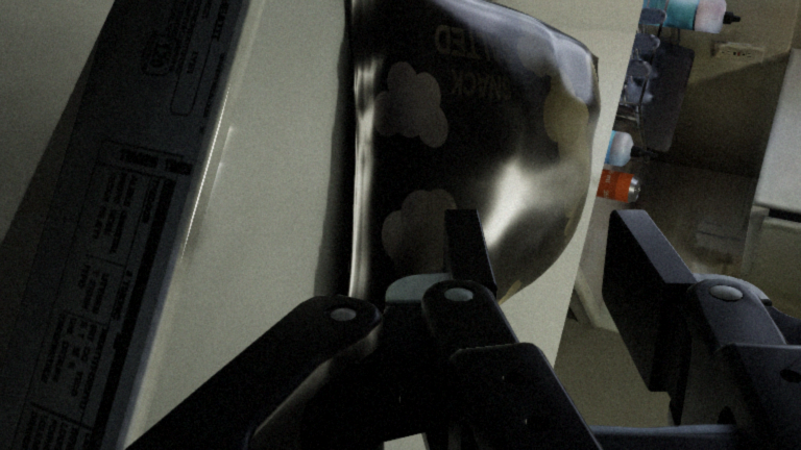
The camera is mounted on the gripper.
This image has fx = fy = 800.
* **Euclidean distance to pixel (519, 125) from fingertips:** 67 mm
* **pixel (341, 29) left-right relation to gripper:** Left
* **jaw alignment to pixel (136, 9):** 86 mm left, then 49 mm up
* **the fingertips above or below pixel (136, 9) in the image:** Below
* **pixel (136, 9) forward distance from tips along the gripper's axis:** 16 mm
